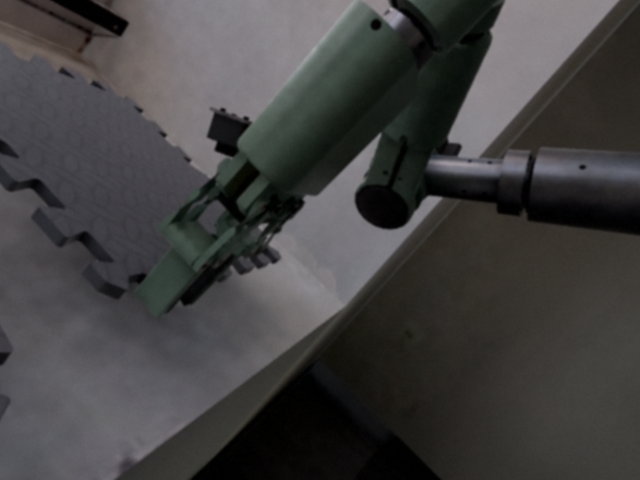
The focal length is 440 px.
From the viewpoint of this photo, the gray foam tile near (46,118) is 0.36 m away.
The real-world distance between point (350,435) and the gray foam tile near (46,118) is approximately 1.35 m.
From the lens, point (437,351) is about 1.41 m away.
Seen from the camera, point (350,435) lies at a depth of 1.44 m.
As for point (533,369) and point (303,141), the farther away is point (533,369).
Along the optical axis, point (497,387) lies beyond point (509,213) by 0.91 m.
